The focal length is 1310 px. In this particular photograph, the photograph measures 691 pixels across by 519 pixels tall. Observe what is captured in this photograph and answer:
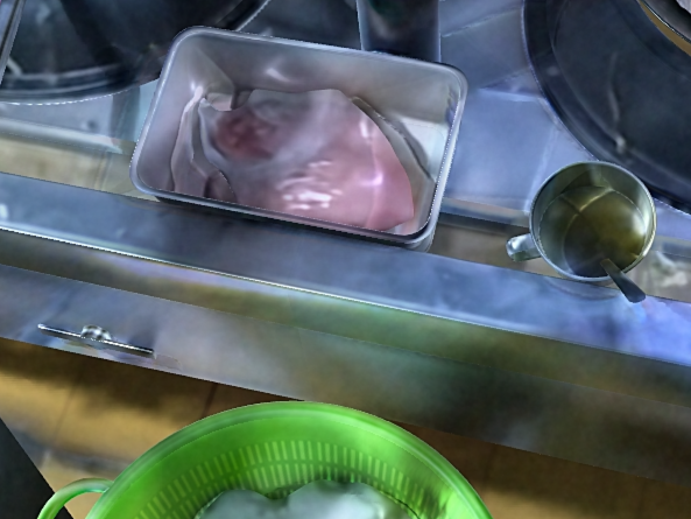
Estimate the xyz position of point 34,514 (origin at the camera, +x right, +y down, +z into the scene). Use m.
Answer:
(-0.315, 0.259, 1.325)

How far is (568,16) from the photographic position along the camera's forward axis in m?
1.225

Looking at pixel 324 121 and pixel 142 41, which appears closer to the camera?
pixel 324 121

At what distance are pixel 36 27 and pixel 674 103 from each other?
1.964 ft

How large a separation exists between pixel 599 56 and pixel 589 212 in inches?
6.51

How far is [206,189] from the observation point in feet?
3.991

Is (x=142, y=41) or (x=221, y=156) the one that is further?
(x=142, y=41)

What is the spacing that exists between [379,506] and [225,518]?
0.140 metres

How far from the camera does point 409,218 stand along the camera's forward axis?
1.128 metres

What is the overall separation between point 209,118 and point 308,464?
32.7cm

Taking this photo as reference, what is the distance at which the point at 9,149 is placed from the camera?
128.8cm

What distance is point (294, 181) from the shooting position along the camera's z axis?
3.753 feet

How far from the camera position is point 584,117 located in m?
1.204

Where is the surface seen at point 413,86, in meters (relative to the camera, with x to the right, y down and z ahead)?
(0.060, -0.154, 1.171)

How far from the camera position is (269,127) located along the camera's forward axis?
1.193 metres

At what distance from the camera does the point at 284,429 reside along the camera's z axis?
44.42 inches

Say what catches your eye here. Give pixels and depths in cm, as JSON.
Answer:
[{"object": "dark sauce bottle", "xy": [393, 13], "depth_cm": 111.6}]
